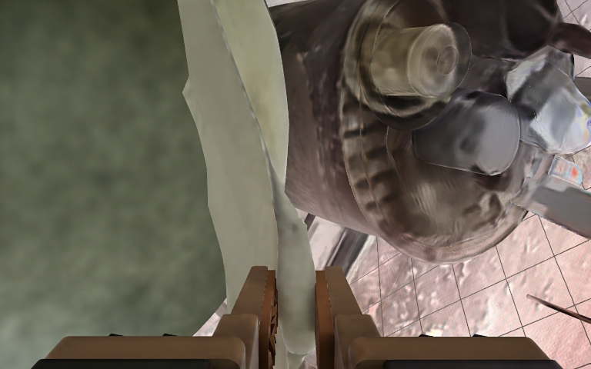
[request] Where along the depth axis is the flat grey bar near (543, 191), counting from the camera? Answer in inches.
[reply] Approximately 25.0 inches
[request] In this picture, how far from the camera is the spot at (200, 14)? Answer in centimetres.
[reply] Approximately 16.5 centimetres
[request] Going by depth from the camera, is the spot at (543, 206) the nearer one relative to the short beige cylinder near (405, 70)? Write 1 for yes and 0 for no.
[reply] 0
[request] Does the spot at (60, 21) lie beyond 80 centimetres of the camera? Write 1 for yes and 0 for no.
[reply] 0
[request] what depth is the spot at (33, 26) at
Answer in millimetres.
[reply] Approximately 314 millimetres
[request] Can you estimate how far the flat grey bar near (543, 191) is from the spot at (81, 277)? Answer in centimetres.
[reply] Approximately 55.0 centimetres
